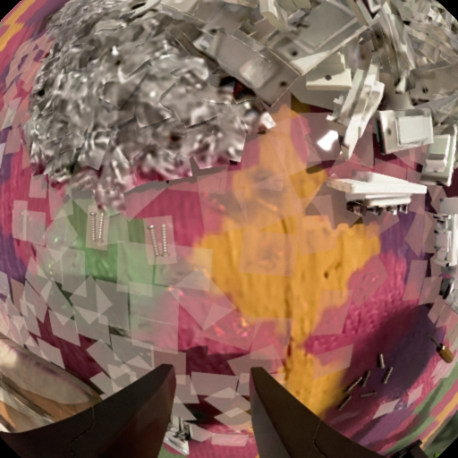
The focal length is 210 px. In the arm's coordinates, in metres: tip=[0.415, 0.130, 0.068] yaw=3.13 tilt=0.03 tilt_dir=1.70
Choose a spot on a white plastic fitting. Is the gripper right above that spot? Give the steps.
White plastic fitting: at (367, 190)
Where the gripper would land: (217, 327)
Error right in the image ≈ 0.066 m
Error up in the image ≈ 0.070 m
Image right, in the arm's axes = (cos(yaw), sin(yaw)) = (cos(3.13), sin(3.13)) = (-1.000, 0.012)
Image up, in the arm's axes = (-sin(yaw), cos(yaw)) = (-0.012, -1.000)
Move = error right × image right + error up × image up = 0.066 × (-1.000, 0.012) + 0.070 × (-0.012, -1.000) = (-0.067, -0.069) m
New position = tip + move = (0.415, 0.130) + (-0.067, -0.069) = (0.348, 0.061) m
Length of the move = √((-0.067)² + (-0.069)²) = 0.096 m
Lined up (within 0.02 m)? 0.096 ≥ 0.02, so no
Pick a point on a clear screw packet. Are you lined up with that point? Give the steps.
Clear screw packet: at (157, 253)
Where the gripper would land: (217, 327)
Error right in the image ≈ -0.027 m
Error up in the image ≈ 0.041 m
Image right, in the arm's axes = (cos(yaw), sin(yaw)) = (cos(3.13), sin(3.13)) = (-1.000, 0.012)
Image up, in the arm's axes = (-sin(yaw), cos(yaw)) = (-0.012, -1.000)
Move = error right × image right + error up × image up = -0.027 × (-1.000, 0.012) + 0.041 × (-0.012, -1.000) = (0.027, -0.041) m
New position = tip + move = (0.415, 0.130) + (0.027, -0.041) = (0.442, 0.089) m
Length of the move = √(0.027² + (-0.041)²) = 0.049 m
Lined up (within 0.02 m)? 0.049 ≥ 0.02, so no
